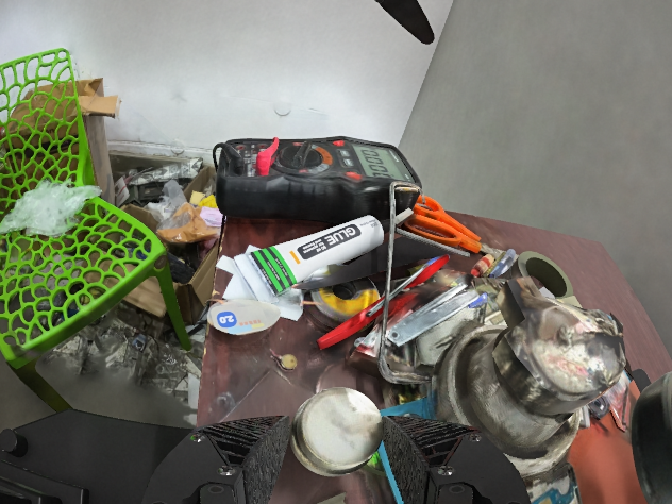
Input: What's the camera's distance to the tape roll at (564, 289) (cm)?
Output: 30.3cm
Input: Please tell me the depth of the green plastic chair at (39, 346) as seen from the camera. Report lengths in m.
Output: 0.434m
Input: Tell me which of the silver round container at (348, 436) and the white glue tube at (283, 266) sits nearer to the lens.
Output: the silver round container
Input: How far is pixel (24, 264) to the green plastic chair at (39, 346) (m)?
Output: 0.237m
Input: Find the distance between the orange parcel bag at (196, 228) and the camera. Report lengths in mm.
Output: 947mm
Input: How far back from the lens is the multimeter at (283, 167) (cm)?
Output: 27.7cm
